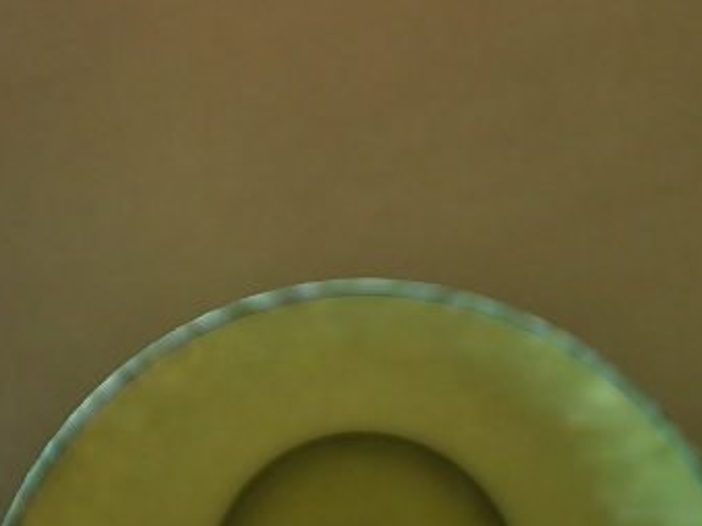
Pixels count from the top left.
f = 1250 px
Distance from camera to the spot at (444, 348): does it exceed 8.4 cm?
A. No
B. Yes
B
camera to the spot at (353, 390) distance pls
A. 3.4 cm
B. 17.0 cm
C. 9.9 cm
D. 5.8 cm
B
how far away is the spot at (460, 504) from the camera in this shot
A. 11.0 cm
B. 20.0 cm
B
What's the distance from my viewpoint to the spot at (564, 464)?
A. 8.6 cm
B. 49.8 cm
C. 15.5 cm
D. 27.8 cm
C
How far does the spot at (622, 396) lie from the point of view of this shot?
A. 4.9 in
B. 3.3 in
A
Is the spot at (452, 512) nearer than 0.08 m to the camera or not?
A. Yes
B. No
B
